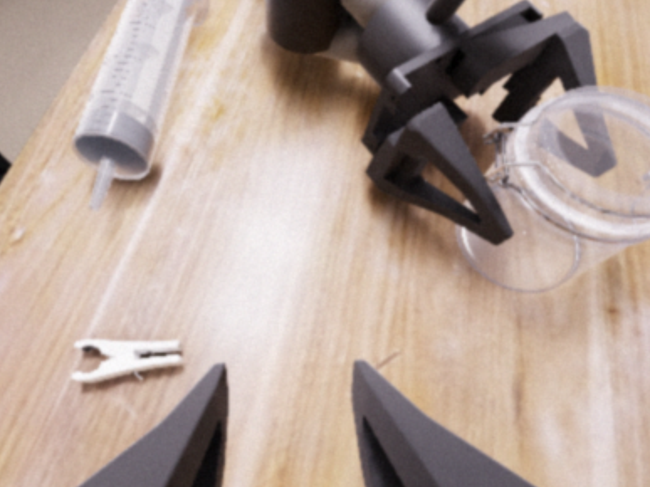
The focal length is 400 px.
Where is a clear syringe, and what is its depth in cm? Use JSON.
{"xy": [158, 15], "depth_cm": 28.1}
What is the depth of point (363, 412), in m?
0.10
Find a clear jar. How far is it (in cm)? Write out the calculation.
Location: (570, 168)
Endpoints: (546, 100), (623, 248)
Size in the image = sqrt((623 - 546)^2 + (248 - 100)^2) = 167 px
Actual size ≈ 7.6 cm
Distance = focal length * actual size / size in the image = 400 * 7.6 / 167 = 18.2 cm
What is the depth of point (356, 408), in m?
0.11
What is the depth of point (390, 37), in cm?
23.3
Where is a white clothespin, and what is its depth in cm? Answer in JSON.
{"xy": [120, 353], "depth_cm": 22.2}
